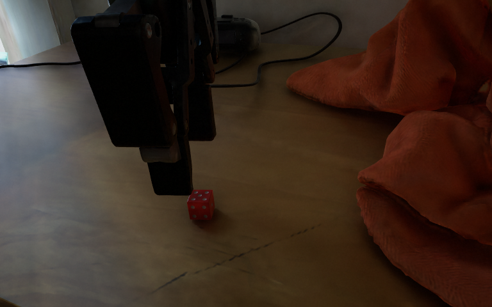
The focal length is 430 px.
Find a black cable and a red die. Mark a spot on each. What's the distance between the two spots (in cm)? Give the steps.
Black cable: at (339, 27), depth ≈ 54.0 cm
Red die: at (205, 210), depth ≈ 27.1 cm
Offset in the image plane ≈ 24.3 cm
Depth offset = 54.0 − 27.1 = 26.9 cm
Total distance = √(offset in the image plane² + depth offset²) = √(24.3² + 26.9²) = 36.3 cm
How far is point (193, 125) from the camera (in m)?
0.280
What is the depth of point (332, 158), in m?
0.328
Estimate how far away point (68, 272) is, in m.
0.244
